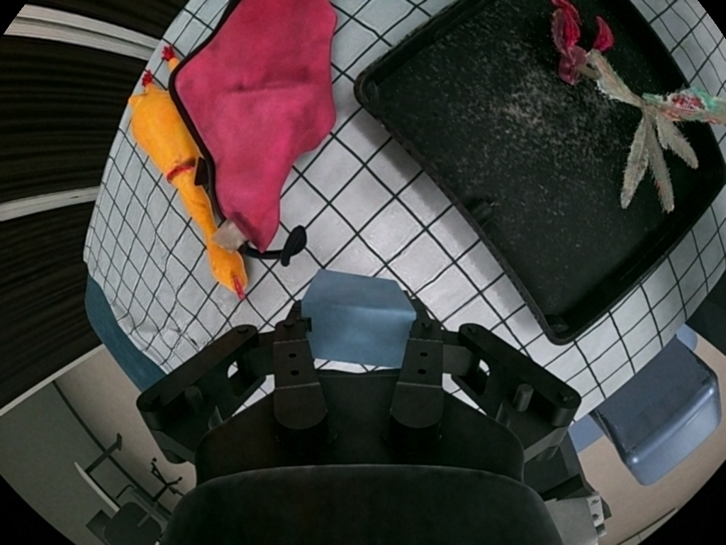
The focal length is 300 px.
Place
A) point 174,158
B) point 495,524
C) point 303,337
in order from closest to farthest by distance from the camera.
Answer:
point 495,524
point 303,337
point 174,158

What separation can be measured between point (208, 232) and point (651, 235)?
444mm

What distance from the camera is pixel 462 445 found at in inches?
2.33

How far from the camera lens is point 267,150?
0.616 feet

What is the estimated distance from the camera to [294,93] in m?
0.197

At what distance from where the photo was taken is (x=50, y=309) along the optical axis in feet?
1.702

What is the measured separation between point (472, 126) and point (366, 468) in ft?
0.810

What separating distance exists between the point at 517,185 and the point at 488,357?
0.180 m

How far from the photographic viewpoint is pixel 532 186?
21.4 centimetres

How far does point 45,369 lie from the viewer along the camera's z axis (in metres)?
0.494

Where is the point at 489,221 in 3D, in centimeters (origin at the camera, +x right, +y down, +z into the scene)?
(10.6, -4.3, 23.0)

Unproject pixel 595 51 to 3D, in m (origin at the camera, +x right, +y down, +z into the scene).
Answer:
(0.180, -0.171, 0.133)

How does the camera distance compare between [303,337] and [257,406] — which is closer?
[257,406]

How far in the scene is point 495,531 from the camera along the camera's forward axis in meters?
0.022

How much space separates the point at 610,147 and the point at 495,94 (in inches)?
4.61

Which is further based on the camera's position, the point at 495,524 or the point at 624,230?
the point at 624,230

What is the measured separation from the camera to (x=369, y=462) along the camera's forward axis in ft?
0.185
